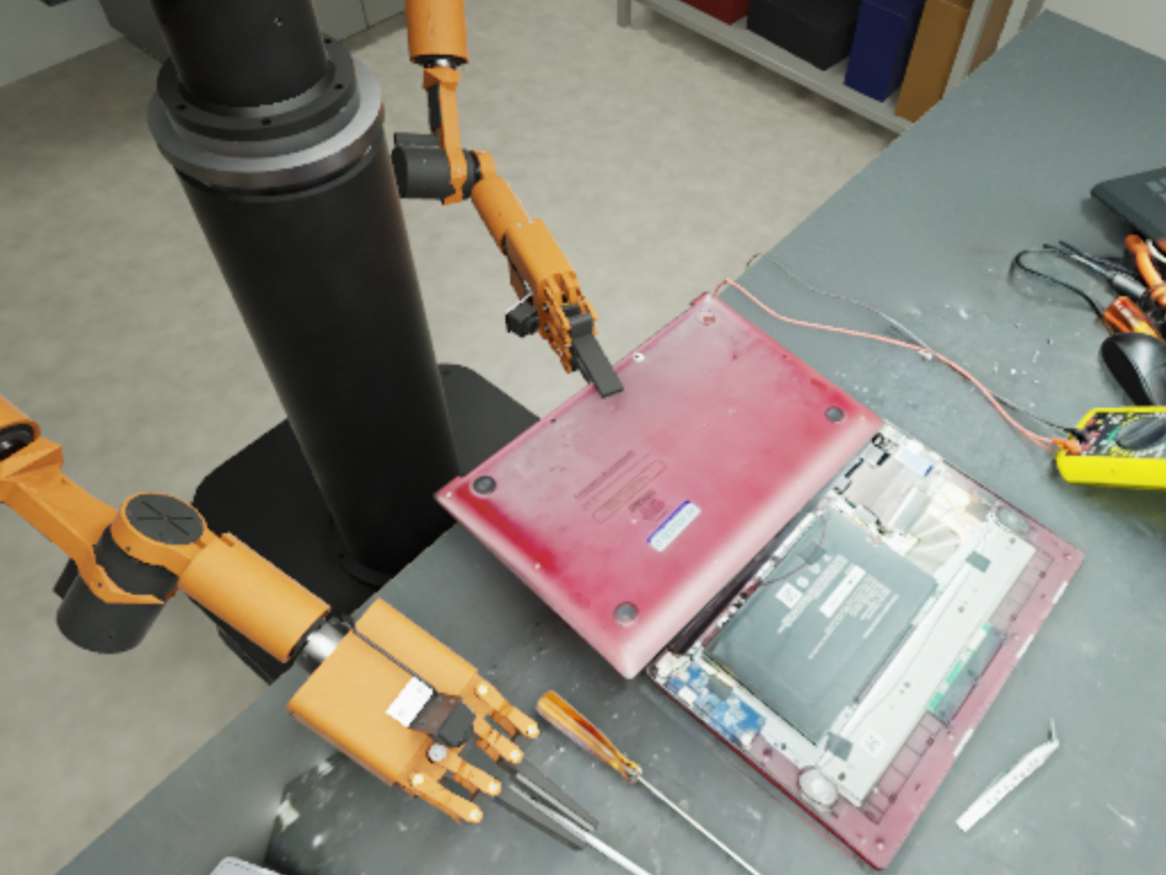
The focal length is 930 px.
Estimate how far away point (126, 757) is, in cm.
136.3
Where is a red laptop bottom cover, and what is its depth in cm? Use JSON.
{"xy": [743, 411], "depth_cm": 83.9}
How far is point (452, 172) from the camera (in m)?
0.95
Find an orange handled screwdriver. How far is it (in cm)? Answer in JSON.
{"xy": [613, 757], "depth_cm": 68.1}
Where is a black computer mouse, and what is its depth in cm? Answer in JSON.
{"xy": [1151, 363], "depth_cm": 93.2}
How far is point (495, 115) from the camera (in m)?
2.36
